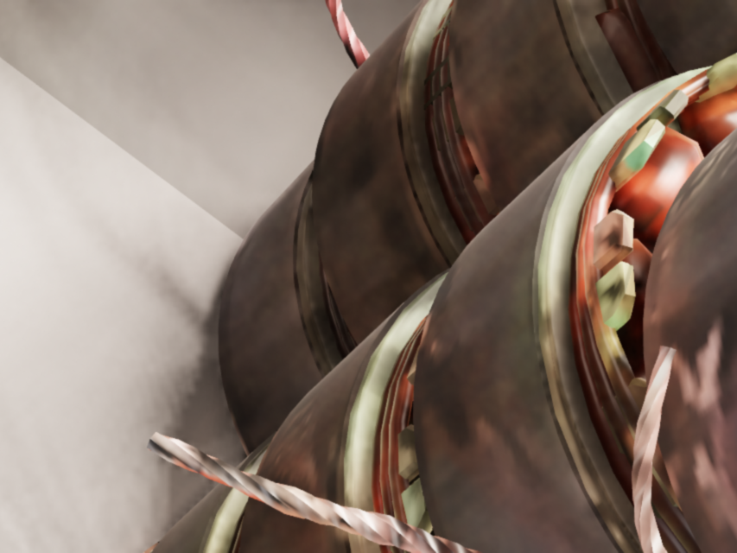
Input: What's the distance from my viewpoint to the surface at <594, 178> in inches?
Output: 19.1 inches
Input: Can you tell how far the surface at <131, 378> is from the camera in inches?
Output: 27.6 inches
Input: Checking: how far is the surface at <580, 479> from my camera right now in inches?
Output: 18.2 inches
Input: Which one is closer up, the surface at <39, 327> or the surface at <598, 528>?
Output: the surface at <598, 528>
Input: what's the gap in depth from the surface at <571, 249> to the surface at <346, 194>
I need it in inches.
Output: 6.8 inches
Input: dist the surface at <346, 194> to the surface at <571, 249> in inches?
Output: 7.0 inches
